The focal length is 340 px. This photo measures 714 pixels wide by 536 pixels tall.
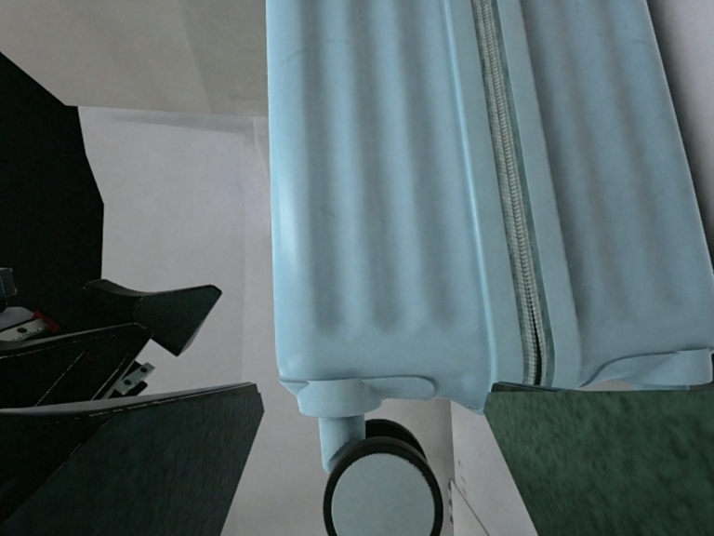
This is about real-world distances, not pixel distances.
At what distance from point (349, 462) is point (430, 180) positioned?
140 millimetres

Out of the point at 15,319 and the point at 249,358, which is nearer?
the point at 15,319

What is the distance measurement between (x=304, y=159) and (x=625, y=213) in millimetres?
169

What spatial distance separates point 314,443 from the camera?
2.476 ft

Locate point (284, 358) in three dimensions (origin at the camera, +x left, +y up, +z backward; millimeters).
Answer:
(35, -44, -165)

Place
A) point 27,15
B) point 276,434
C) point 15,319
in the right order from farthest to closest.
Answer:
1. point 276,434
2. point 27,15
3. point 15,319

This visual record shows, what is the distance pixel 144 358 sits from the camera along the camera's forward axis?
32.21 inches

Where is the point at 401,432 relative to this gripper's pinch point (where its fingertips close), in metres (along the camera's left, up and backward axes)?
(-0.021, -0.057, -0.088)

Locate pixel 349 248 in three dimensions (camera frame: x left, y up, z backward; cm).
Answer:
(0.4, 0.9, -16.7)

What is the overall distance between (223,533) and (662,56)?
3.349 feet

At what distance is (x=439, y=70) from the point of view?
184mm

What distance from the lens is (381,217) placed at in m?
0.170

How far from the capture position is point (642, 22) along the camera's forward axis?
198mm

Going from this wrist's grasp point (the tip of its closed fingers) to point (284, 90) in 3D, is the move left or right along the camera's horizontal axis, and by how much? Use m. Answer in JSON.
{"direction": "left", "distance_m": 0.042}

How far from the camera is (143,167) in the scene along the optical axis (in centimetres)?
82.4

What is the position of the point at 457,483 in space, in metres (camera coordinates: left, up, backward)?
(-0.186, -0.396, -0.620)

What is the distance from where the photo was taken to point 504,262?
161 millimetres

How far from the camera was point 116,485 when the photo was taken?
0.145 ft

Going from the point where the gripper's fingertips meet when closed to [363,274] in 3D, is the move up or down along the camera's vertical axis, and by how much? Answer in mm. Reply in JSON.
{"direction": "up", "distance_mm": 29}

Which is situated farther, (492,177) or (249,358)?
(249,358)

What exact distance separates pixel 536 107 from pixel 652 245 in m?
0.093

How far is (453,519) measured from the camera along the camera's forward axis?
64.8 cm

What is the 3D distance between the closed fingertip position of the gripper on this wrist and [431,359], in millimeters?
71

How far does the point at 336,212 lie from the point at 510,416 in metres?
0.118

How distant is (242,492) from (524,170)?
87.9cm

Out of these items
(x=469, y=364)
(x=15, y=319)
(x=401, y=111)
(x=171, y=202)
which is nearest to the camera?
(x=469, y=364)

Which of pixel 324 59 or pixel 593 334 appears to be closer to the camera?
pixel 593 334
